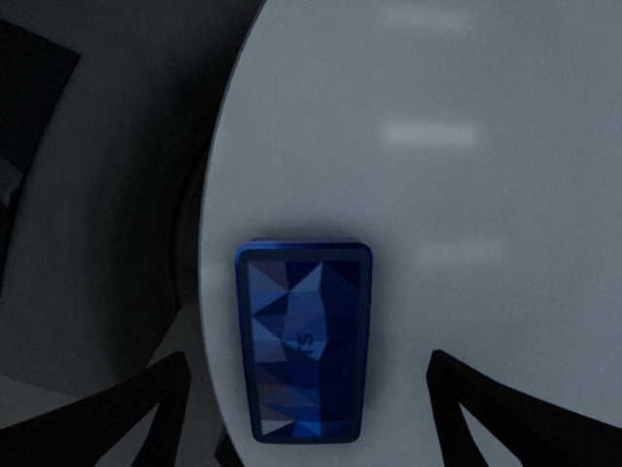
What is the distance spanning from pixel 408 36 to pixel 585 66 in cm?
11.3

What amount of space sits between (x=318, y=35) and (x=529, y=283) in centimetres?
15.1

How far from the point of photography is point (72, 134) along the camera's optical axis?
329 millimetres

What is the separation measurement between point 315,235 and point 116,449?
4.934 ft

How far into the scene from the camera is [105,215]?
365 mm

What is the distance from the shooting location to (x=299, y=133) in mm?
119

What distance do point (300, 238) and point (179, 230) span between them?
0.750 metres

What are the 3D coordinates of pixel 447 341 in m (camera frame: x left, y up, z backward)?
(-0.064, -0.051, -0.134)

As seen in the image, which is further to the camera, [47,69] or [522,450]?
[47,69]

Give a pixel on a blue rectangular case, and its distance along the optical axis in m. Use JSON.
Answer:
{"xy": [322, 351], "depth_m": 0.112}

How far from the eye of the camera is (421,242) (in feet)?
0.414

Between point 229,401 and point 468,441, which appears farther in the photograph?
point 229,401

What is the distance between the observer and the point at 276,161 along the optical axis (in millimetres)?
121

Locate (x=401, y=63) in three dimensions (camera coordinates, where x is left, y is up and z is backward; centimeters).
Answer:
(-3.8, 7.0, -11.5)

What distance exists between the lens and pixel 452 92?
11.7 cm

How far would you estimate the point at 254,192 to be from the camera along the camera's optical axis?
0.402 feet

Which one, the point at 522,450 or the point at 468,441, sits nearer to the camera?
the point at 522,450

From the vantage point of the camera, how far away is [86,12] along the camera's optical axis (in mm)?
300
